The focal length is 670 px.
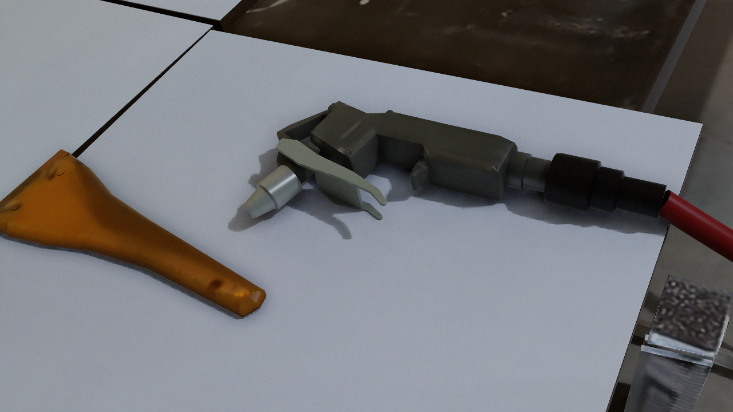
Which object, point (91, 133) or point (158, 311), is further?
point (91, 133)

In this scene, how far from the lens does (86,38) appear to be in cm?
44.8

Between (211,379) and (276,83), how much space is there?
0.596 ft

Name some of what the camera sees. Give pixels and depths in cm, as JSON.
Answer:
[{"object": "red air hose", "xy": [690, 216], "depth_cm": 25.8}, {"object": "grey air blow gun", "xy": [376, 140], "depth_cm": 30.6}]

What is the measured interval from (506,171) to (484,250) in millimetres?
35

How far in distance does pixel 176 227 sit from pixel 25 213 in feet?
0.265

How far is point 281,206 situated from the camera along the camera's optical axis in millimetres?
313

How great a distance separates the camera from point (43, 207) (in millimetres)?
331

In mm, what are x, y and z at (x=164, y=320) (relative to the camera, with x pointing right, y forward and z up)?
(-85, 281, -48)

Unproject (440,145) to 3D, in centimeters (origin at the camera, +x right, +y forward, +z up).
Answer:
(3.2, 29.2, 2.7)

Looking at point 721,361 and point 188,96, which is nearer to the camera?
point 188,96

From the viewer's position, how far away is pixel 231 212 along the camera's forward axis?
0.316 metres

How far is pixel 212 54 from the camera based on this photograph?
0.409 meters

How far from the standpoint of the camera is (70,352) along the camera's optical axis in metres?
0.279

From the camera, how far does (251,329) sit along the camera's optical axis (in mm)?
271

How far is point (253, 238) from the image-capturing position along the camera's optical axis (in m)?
0.303

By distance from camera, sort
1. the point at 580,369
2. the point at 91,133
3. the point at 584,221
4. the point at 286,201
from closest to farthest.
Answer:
the point at 580,369
the point at 584,221
the point at 286,201
the point at 91,133

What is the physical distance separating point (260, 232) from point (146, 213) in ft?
0.208
